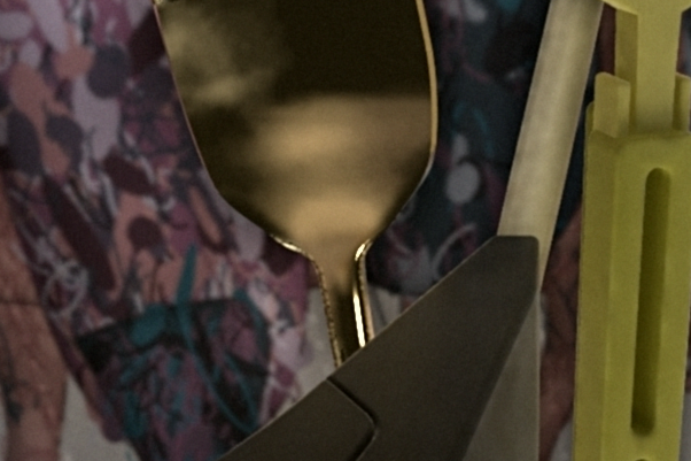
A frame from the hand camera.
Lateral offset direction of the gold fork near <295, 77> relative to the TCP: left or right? left
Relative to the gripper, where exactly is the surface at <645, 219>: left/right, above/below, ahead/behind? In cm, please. right 0.1 centimetres, up 0.1 centimetres, forward 1.2 centimetres
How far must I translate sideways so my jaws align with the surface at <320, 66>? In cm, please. left 3.1 centimetres
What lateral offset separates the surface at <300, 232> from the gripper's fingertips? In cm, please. left 3.4 centimetres
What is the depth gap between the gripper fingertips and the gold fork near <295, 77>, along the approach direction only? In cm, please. 1.7 centimetres
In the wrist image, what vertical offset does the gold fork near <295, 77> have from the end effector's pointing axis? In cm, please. up 1.4 centimetres
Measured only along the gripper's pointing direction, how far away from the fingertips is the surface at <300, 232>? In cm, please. 1.2 centimetres
